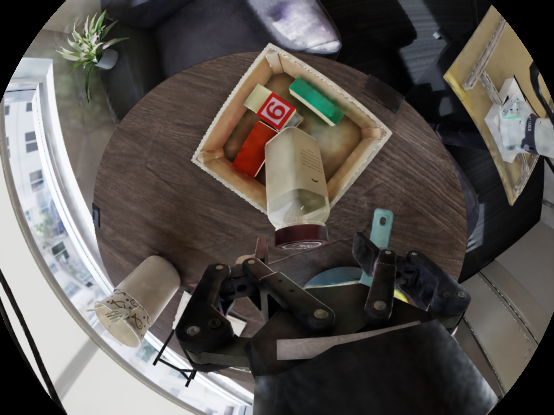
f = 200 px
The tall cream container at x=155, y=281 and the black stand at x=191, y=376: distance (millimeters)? About 217 mm
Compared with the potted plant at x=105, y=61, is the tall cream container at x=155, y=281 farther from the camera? No
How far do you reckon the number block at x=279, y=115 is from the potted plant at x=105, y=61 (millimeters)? About 998 mm
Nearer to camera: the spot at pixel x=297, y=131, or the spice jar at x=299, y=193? The spice jar at x=299, y=193
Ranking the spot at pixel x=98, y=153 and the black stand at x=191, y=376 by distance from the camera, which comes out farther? The spot at pixel x=98, y=153
